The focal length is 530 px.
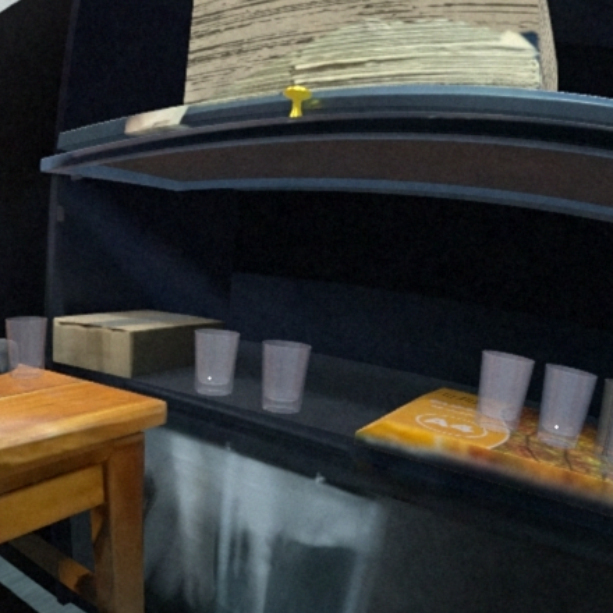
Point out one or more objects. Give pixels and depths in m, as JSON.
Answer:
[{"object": "clear glass", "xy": [496, 396], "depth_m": 0.464}, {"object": "yellow photo paper pack", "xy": [445, 424], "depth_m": 0.473}]

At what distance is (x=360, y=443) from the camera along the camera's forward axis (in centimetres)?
46.4

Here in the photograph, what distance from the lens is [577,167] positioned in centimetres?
45.3

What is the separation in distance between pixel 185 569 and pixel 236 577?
0.080 meters

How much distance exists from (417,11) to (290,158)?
0.785 feet

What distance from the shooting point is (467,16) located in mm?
436

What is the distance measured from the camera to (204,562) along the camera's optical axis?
0.579m

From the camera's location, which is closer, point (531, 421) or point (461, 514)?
point (461, 514)

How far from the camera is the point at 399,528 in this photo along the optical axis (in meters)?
0.467

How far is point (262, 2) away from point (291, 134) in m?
0.197

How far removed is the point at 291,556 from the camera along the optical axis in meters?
0.522

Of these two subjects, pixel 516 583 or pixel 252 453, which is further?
pixel 252 453

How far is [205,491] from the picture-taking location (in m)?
0.576

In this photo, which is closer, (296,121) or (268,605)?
(296,121)

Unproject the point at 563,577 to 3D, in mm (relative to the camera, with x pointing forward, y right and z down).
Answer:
(392, 237, 221)

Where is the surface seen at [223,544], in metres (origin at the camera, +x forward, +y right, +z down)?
(0.565, -0.093, 0.272)

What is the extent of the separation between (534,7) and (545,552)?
47.7cm

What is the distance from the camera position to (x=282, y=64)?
0.526 metres
